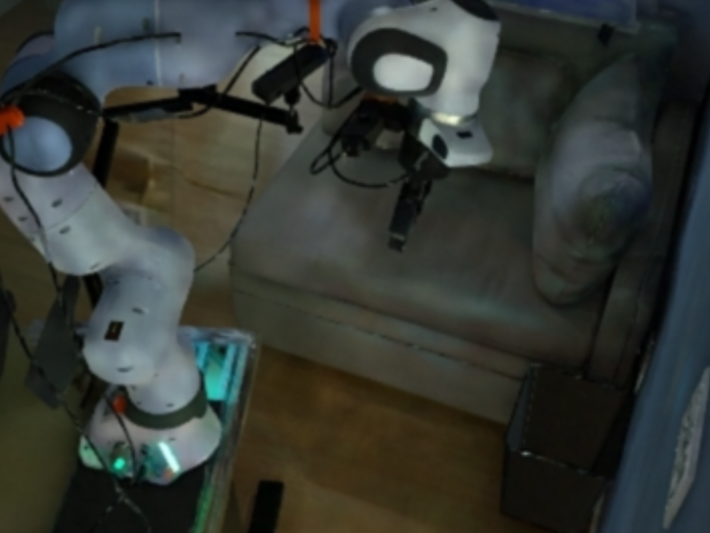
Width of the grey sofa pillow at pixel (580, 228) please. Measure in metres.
0.31
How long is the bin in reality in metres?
0.40
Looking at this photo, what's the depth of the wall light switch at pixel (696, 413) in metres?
0.98
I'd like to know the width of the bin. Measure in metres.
0.27
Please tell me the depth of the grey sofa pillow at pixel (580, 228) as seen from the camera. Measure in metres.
1.98
